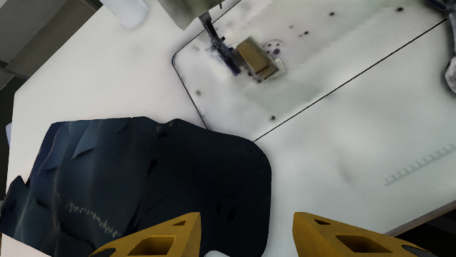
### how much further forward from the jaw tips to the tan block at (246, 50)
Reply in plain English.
It's 14.2 cm.

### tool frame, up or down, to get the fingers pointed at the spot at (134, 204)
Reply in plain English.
In gripper coordinates, pointing straight at the spot at (134, 204) requires the gripper to move down.

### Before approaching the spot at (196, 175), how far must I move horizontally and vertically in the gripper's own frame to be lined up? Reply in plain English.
The alignment correction needed for the spot at (196, 175) in the end effector's frame is 4.4 cm left and 3.0 cm down.

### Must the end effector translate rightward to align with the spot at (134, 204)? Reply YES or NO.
NO

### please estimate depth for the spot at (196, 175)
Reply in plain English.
The camera is 16.7 cm from the spot at (196, 175).

